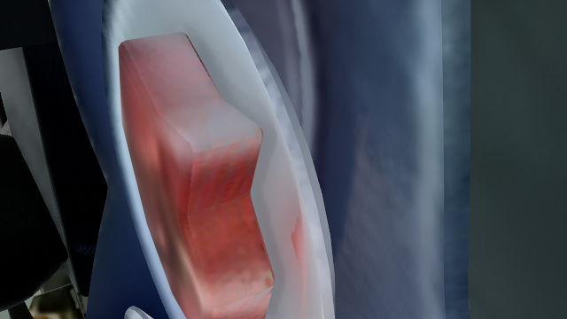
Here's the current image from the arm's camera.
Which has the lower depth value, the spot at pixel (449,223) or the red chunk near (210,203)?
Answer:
the spot at pixel (449,223)
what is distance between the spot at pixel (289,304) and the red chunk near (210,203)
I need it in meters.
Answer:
0.041 meters
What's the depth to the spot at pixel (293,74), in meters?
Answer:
0.170 meters
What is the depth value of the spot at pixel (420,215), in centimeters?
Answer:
14.1 centimeters
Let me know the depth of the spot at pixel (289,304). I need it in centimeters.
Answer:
17.3 centimeters
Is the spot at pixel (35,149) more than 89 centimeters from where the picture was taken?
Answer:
nope
